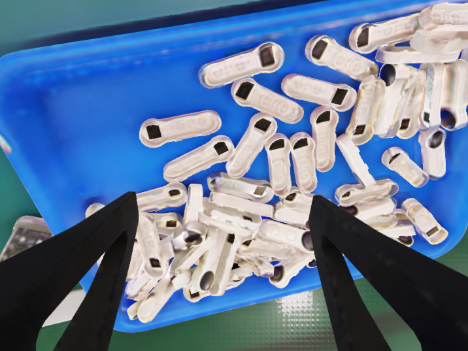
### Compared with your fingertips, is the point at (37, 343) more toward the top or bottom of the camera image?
bottom

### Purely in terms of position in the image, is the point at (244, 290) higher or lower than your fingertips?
lower

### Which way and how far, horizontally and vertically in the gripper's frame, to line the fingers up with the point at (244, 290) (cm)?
2.3 right, 17.6 down

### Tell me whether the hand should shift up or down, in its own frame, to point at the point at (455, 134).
down

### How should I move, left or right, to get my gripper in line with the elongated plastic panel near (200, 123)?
left

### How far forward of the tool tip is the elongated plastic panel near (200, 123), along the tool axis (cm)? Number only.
9.3

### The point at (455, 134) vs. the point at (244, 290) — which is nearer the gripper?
point at (244, 290)

